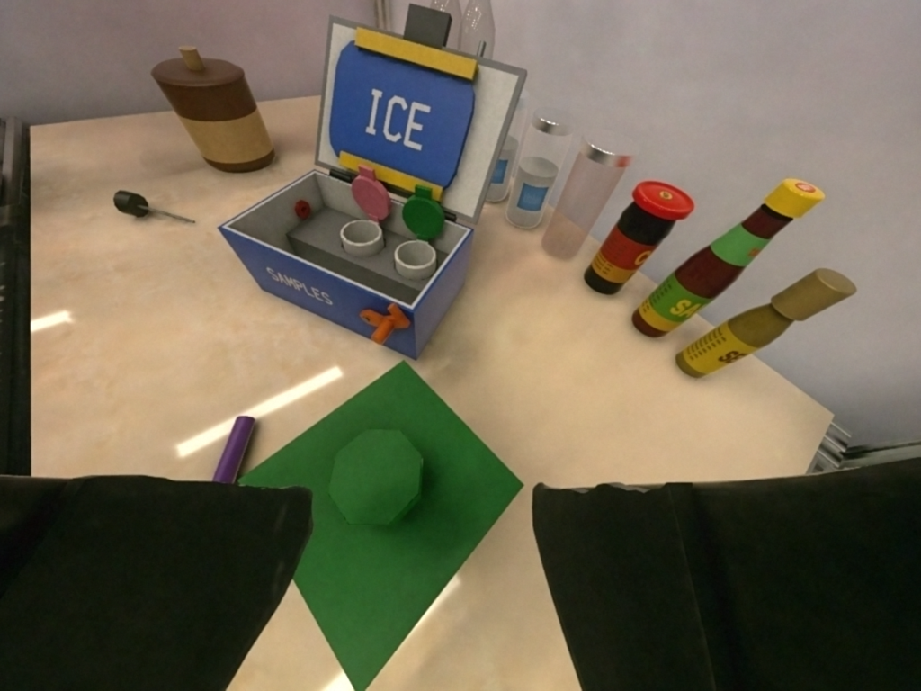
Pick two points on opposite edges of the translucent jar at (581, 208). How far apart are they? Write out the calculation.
Real size ≈ 6.0 cm
Edge pixels: (558, 199), (598, 215)
Size in pixels = √((598 - 558)² + (215 - 199)²) = 43 px
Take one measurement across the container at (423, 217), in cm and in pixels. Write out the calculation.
Real size ≈ 9.6 cm
Edge pixels: (412, 279), (428, 187)
Size in pixels = √((428 - 412)² + (279 - 187)²) = 93 px
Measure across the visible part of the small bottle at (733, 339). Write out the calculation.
Real size ≈ 4.4 cm
Edge pixels: (725, 321), (743, 358)
Size in pixels = √((743 - 725)² + (358 - 321)²) = 41 px
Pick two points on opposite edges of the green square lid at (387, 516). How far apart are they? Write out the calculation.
Real size ≈ 9.3 cm
Edge pixels: (318, 421), (441, 591)
Size in pixels = √((441 - 318)² + (591 - 421)²) = 210 px
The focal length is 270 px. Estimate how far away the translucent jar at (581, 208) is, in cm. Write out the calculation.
Distance = focal length · real size / size in pixels = 270 · 6.0 / 43 = 37.7 cm
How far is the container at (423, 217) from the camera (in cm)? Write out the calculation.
Distance = focal length · real size / size in pixels = 270 · 9.6 / 93 = 27.9 cm
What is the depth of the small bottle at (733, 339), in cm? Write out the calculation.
Distance = focal length · real size / size in pixels = 270 · 4.4 / 41 = 29.0 cm
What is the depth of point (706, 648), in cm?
2.3
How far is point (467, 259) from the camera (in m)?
0.340
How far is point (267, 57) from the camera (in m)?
0.615
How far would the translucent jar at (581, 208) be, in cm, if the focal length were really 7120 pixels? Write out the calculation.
Distance = focal length · real size / size in pixels = 7120 · 6.0 / 43 = 993.5 cm
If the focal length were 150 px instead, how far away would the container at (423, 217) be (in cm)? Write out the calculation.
Distance = focal length · real size / size in pixels = 150 · 9.6 / 93 = 15.5 cm
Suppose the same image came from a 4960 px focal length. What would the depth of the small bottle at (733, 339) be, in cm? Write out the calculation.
Distance = focal length · real size / size in pixels = 4960 · 4.4 / 41 = 532.3 cm
